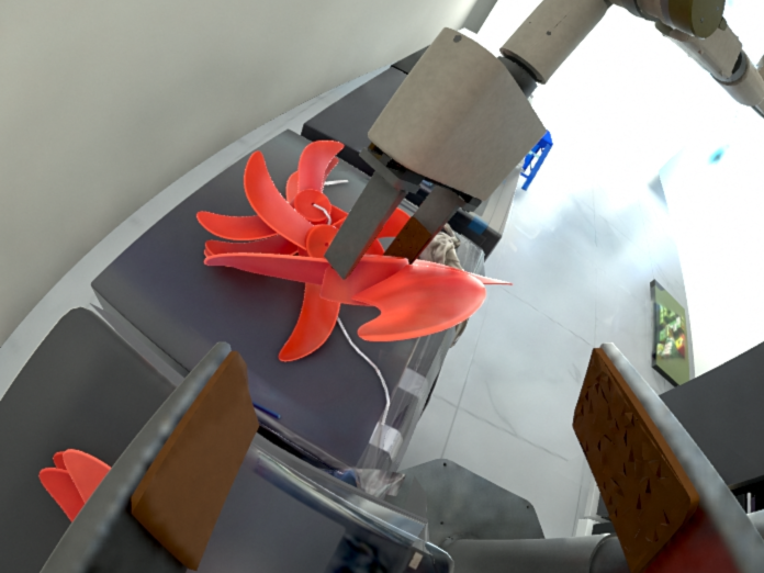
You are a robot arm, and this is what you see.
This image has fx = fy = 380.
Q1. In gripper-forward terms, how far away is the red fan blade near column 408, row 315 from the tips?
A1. About 6.5 centimeters, forward only.

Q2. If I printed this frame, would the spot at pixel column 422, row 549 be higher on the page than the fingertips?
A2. No.

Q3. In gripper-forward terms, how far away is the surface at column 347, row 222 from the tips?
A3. About 19.1 centimeters, forward only.

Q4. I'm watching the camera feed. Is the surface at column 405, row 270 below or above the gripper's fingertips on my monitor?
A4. The surface at column 405, row 270 appears above the gripper's fingertips in the shot.

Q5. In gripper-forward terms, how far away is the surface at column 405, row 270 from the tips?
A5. About 19.6 centimeters, forward only.

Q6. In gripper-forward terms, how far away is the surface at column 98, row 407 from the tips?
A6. About 15.2 centimeters, forward only.

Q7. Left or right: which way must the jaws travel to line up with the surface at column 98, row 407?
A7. left

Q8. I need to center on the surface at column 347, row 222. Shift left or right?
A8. Left, judging by the image.

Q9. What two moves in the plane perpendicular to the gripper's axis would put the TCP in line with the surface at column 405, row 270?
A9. Aligning the claw with the surface at column 405, row 270 in the gripper frame takes 1.0 centimeters left and 3.9 centimeters down.

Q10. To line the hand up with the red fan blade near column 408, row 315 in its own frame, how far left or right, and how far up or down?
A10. The sideways and vertical offset from the gripper's axis to the red fan blade near column 408, row 315 is 0.3 centimeters left and 1.1 centimeters down.

